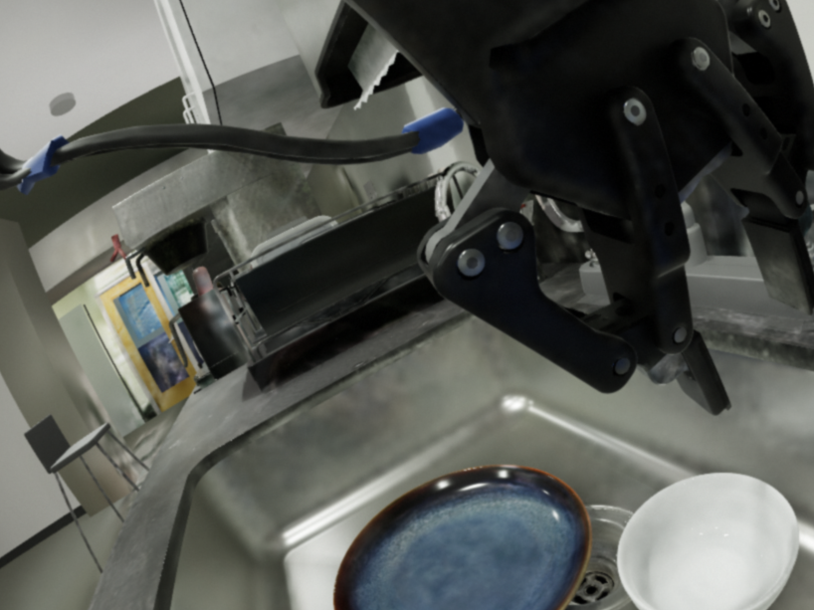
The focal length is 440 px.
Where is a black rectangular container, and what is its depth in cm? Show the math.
Position in the image: (302, 305)
Endpoints: (321, 222), (379, 332)
Size in the image = √((379 - 321)² + (332 - 222)²) = 124 px
Actual size ≈ 16.8 cm
Depth = focal length · actual size / size in the image = 440 · 16.8 / 124 = 59.6 cm
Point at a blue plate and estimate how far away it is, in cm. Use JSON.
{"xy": [490, 549], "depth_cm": 35.4}
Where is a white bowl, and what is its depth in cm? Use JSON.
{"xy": [683, 570], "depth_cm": 25.0}
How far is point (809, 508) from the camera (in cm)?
21.5
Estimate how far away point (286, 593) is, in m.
0.395
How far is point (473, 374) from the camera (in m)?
0.543
